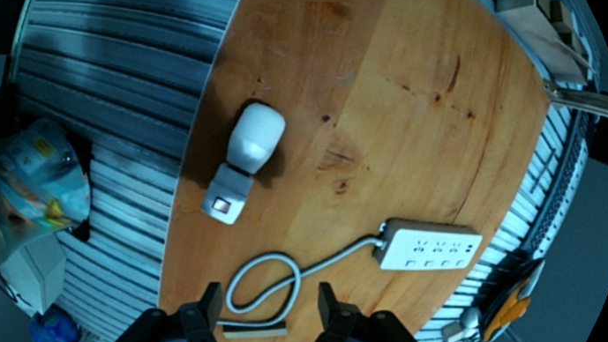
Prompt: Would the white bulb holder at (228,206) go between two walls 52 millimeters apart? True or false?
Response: true

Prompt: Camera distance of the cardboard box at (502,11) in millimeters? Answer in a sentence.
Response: The cardboard box at (502,11) lies at roughly 209 millimeters from the camera.

